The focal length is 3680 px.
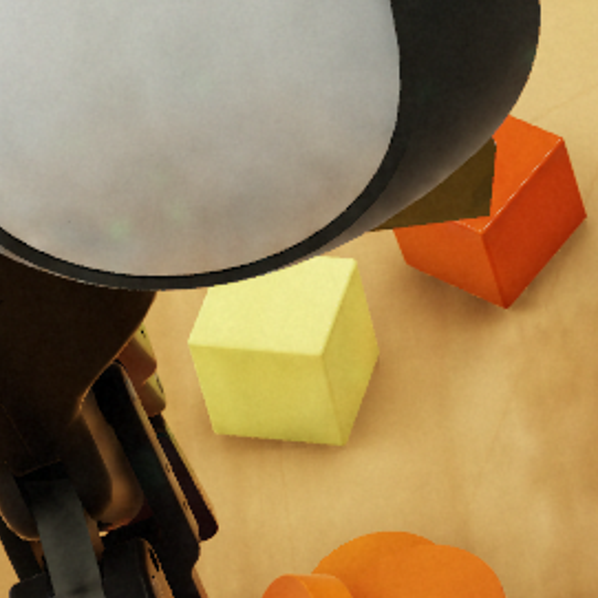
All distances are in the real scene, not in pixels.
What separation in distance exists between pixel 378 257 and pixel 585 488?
0.300 ft

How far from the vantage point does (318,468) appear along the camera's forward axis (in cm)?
85.0

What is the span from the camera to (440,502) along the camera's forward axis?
834 millimetres

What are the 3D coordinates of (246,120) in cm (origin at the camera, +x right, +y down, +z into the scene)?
(-0.7, -2.3, 47.0)

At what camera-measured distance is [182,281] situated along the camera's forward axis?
497 mm

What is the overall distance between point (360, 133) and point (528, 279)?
15.30 inches

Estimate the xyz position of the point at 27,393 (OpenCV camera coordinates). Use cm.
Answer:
(-4.9, 1.7, 65.7)

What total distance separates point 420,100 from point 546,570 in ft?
1.15

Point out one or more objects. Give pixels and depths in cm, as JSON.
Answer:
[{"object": "yellow block", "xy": [272, 362], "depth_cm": 84.1}]

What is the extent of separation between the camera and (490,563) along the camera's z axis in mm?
819

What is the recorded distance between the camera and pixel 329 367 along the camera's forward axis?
2.749 ft

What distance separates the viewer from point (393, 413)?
0.85 metres

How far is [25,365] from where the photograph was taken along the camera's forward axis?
0.65m

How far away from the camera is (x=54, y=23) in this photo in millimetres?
462
